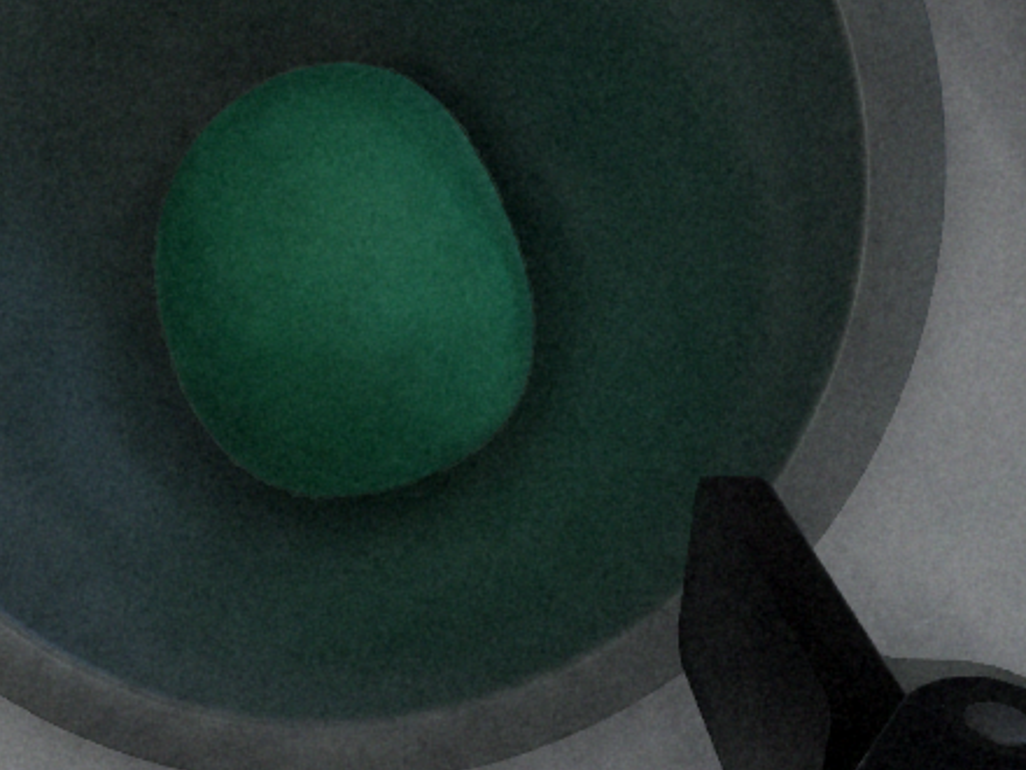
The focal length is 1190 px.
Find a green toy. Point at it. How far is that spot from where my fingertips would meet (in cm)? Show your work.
Where the fingertips would meet: pixel (281, 499), depth ≈ 13.4 cm
Green toy: pixel (325, 241), depth ≈ 16.1 cm
Ahead = object depth - fingertip depth = 16.1 - 13.4 = 2.7 cm
Right of the fingertips ≈ 0.4 cm
Down from the fingertips ≈ -3.3 cm
Total distance = √(ahead² + right² + down²) = √(2.7² + 0.4² + (-3.3)²) = 4.3 cm
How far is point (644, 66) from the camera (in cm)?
19.3
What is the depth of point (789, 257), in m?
0.177
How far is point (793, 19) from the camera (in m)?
0.162
